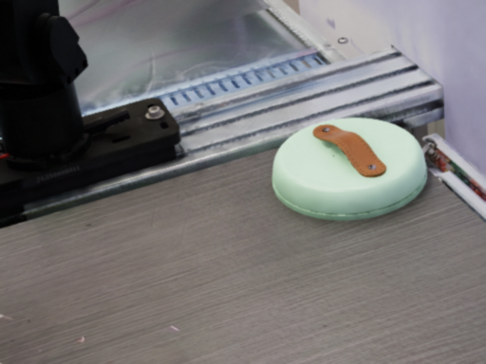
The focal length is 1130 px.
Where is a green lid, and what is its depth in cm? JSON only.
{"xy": [319, 181], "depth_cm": 78.0}
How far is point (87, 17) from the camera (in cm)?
113.0
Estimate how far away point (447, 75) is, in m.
0.902
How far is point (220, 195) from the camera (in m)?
0.819
